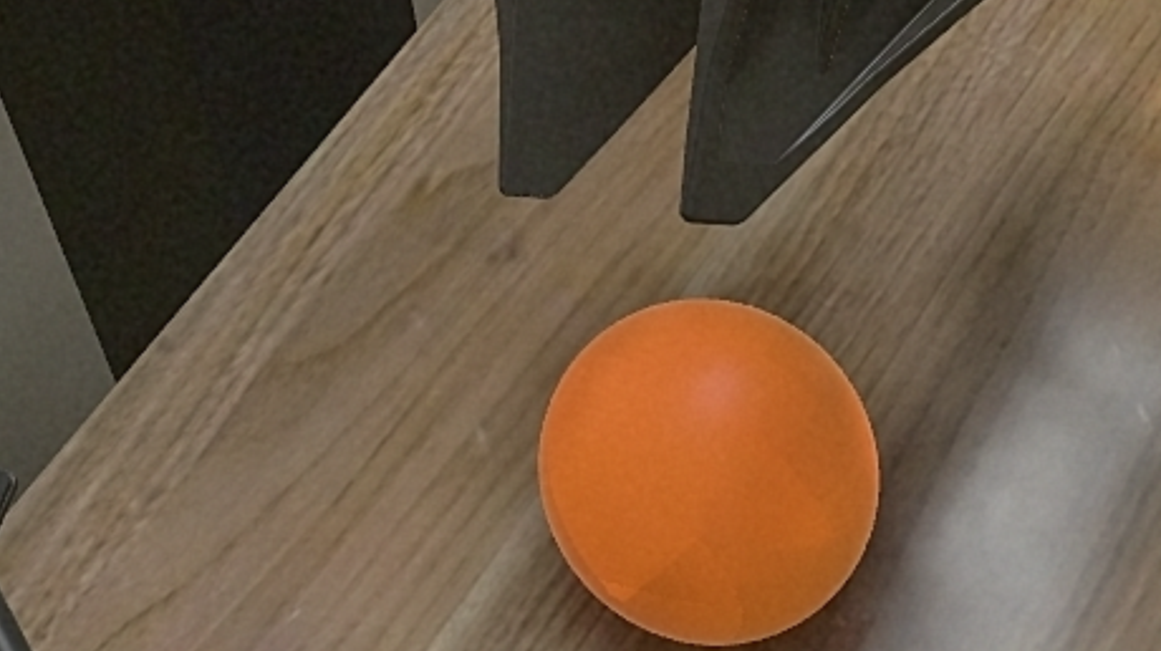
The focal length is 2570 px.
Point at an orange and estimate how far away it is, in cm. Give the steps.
Pixel: (733, 445)
Edge pixels: (707, 300), (707, 645)
Size in the image = 645 - 300 = 345 px
True size ≈ 7.6 cm
Depth = focal length * true size / size in the image = 2570 * 7.6 / 345 = 56.6 cm
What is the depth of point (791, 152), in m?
0.460
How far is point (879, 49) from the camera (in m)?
0.468
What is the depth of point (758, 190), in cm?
45.8
